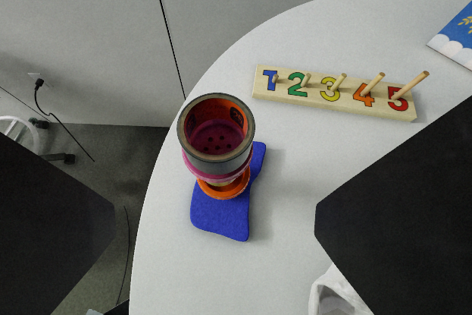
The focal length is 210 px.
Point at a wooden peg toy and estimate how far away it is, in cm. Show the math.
Position in the image: (342, 86)
Endpoints: (253, 89), (412, 96)
Apparent size = sqrt((412 - 253)**2 + (96 - 89)**2) = 159 px
Physical size ~ 21.9 cm
Distance from the camera = focal length * physical size / apparent size = 210 * 21.9 / 159 = 28.9 cm
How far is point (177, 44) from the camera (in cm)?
84.7
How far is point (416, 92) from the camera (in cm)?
31.5
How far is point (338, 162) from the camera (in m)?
0.27
